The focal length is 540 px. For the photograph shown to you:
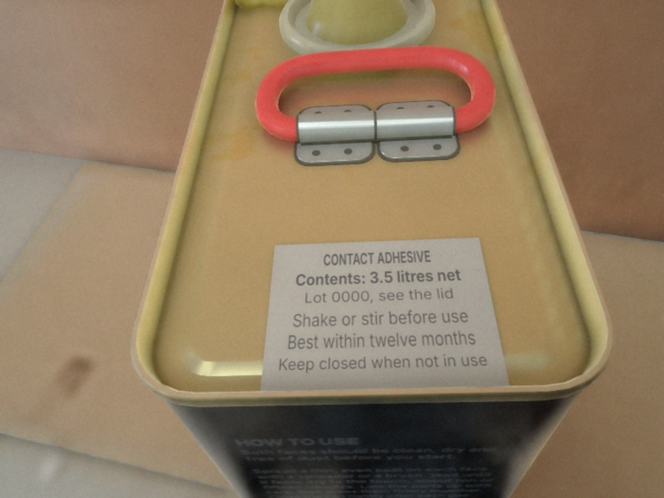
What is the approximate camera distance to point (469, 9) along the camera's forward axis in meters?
0.176

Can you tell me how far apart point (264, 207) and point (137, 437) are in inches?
10.88

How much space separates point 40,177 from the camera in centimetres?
51.8

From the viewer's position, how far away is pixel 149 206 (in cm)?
47.4

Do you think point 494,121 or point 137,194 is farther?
point 137,194

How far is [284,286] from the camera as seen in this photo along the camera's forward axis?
111 mm

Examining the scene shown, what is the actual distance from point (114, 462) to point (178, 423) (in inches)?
1.77

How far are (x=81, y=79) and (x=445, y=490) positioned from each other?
0.437 metres

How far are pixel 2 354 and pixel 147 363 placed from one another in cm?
36.0

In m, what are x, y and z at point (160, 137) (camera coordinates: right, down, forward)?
(-0.151, -0.098, 0.474)

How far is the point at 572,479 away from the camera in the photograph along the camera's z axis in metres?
0.310

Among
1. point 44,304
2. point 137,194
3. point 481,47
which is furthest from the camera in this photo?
point 137,194

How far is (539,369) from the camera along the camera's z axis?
0.097 meters

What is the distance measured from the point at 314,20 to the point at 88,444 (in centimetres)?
30.3

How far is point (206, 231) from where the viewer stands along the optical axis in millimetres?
123

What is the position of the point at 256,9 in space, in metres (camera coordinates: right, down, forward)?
(-0.026, -0.082, 0.185)

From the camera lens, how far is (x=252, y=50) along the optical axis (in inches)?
6.65

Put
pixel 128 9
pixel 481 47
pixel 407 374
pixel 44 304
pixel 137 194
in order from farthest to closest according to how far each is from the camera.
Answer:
1. pixel 137 194
2. pixel 44 304
3. pixel 128 9
4. pixel 481 47
5. pixel 407 374

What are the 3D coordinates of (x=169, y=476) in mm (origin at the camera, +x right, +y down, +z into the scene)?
(-100, 141, 334)

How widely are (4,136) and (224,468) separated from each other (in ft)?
1.736

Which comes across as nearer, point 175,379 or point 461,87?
point 175,379

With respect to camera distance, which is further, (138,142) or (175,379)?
(138,142)

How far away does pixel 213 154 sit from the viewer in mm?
140
